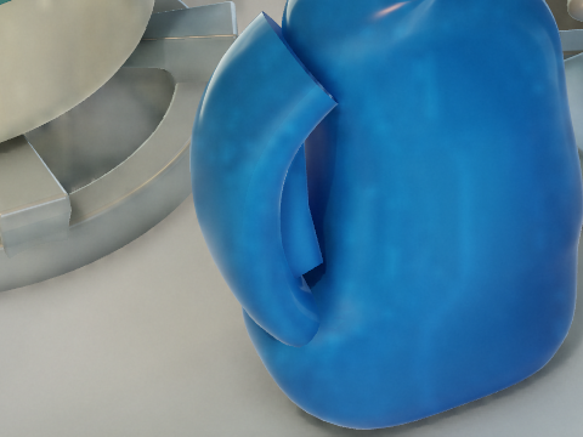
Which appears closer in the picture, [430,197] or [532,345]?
[430,197]

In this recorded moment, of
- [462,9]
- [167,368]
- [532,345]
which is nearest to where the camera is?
[462,9]

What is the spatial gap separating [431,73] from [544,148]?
33 mm

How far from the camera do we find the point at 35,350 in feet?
1.29

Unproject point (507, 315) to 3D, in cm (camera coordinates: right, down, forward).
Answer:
(4.3, 1.9, 35.3)

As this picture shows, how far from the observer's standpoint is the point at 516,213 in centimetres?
33.7

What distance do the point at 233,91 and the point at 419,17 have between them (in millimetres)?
37

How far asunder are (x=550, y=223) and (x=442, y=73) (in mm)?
48

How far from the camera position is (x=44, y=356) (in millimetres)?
392

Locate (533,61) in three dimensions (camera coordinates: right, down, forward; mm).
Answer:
(43, -28, 319)

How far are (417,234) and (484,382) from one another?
48 millimetres

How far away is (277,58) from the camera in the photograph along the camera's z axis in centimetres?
31.3

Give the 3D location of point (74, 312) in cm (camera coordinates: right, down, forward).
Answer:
(-4.9, 2.1, 40.2)

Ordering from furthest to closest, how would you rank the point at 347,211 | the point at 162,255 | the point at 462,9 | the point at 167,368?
the point at 162,255 > the point at 167,368 > the point at 347,211 > the point at 462,9

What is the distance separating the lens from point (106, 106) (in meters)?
0.46

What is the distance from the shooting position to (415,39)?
0.31 m

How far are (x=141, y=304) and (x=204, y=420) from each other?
0.134 feet

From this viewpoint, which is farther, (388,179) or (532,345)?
(532,345)

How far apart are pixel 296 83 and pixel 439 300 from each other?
0.06 meters

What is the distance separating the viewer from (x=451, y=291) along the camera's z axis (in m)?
0.34

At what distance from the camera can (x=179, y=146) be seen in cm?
42.6

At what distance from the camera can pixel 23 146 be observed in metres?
0.41

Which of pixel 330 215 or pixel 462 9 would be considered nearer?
pixel 462 9
